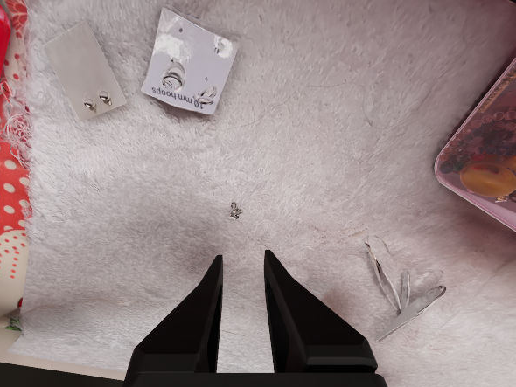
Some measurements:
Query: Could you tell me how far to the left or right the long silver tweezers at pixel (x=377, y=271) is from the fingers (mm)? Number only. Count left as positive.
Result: -109
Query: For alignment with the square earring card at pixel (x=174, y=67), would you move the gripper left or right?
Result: left
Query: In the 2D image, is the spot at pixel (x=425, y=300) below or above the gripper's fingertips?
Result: below
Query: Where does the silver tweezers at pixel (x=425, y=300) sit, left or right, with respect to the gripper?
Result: right
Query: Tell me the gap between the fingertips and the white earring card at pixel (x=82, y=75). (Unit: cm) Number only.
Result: 12.9
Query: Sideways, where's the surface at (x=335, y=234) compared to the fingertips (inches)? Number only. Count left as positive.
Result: -2.8
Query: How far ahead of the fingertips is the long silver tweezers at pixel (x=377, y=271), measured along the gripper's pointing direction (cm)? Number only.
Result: 4.4
